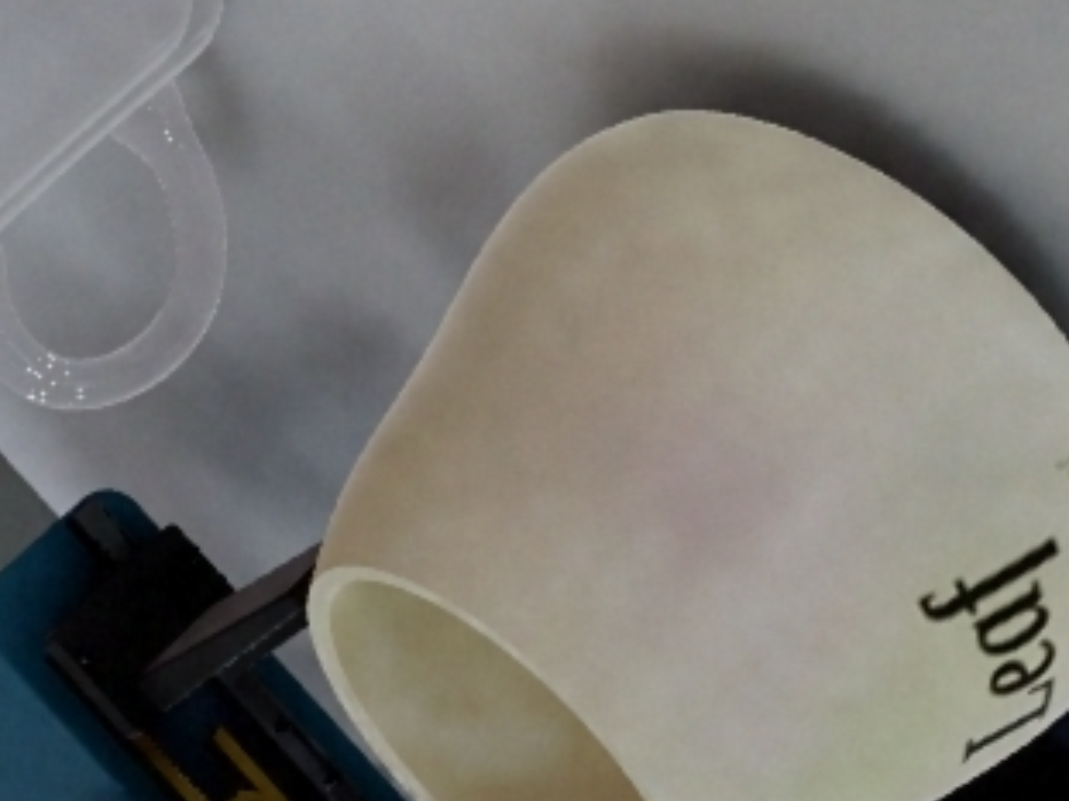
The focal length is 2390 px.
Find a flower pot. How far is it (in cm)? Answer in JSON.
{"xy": [696, 479], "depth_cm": 30.9}
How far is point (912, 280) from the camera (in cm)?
31.9
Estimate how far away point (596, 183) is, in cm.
34.5
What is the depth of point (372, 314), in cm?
49.5
